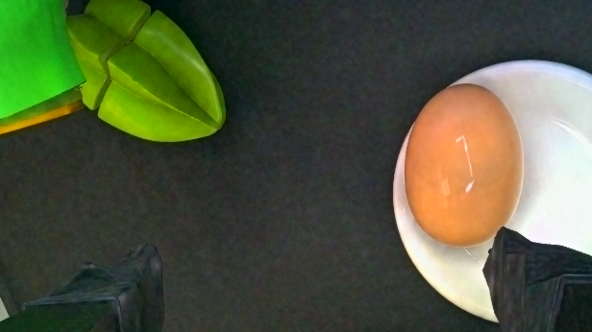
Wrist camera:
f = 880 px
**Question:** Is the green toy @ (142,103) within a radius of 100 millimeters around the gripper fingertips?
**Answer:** No.

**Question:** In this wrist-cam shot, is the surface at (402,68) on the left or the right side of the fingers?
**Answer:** Right.

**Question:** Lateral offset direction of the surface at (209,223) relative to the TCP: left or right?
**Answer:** Left.

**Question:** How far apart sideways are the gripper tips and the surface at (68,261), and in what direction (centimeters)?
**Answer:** Left: 10.5 centimeters.

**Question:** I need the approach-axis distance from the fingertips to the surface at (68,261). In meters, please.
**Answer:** 0.228 meters.

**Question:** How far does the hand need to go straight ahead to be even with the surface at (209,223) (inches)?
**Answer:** 8.2 inches.

